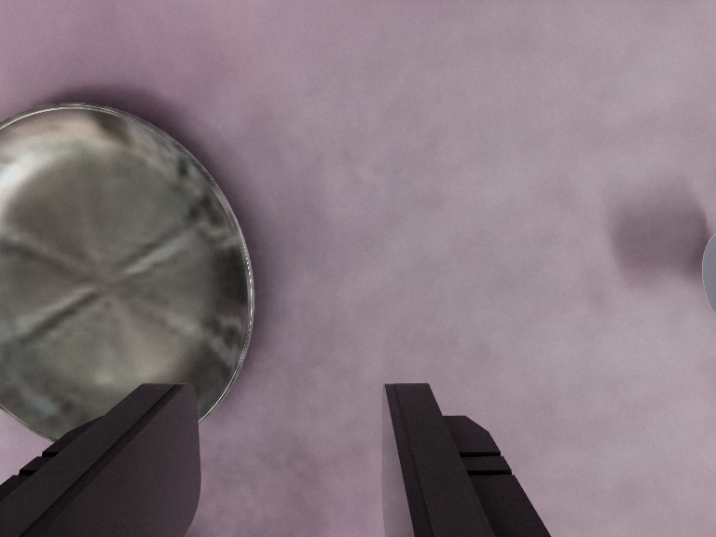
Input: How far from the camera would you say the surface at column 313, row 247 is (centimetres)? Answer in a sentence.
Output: Looking through the camera, the surface at column 313, row 247 is about 19.0 cm away.
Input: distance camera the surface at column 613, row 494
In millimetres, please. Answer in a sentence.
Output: The distance between the lens and the surface at column 613, row 494 is 185 mm.
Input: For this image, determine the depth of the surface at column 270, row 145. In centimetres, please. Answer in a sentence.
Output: Along the camera's viewing axis, the surface at column 270, row 145 is 18.6 cm out.
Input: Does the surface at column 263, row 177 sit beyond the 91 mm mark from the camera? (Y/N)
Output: Y
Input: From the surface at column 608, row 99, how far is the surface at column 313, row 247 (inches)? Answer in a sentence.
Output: The distance from the surface at column 608, row 99 to the surface at column 313, row 247 is 4.5 in.
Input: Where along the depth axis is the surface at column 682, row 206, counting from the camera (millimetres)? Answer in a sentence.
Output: From the lens, the surface at column 682, row 206 is about 166 mm away.
